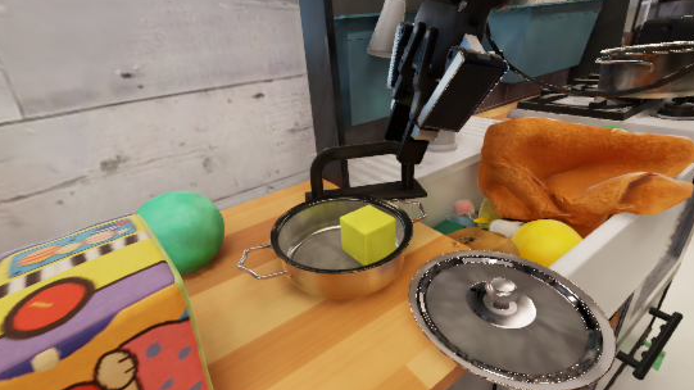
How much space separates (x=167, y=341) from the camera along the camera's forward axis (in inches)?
4.32

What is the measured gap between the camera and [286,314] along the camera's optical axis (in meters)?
0.198

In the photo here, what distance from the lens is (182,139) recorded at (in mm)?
280

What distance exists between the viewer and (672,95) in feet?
1.420

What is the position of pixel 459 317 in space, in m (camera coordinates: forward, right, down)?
(0.188, 0.062, 0.068)

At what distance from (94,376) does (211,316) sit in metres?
0.105

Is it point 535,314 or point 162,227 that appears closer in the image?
point 535,314

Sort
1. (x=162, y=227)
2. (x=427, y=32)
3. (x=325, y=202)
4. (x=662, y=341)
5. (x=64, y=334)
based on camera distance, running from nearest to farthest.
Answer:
1. (x=64, y=334)
2. (x=162, y=227)
3. (x=427, y=32)
4. (x=325, y=202)
5. (x=662, y=341)

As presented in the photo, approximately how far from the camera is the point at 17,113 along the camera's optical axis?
0.208 meters

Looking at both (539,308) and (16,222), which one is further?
(16,222)

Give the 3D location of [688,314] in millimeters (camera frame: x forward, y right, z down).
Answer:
(894, 850, 298)

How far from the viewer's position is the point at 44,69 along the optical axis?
209mm

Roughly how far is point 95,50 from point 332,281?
24.3 centimetres

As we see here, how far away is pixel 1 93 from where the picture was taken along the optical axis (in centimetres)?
20.0

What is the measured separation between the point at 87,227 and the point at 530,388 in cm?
21.3

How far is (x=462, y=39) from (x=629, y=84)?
1.253 feet

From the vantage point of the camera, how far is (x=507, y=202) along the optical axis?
1.208ft
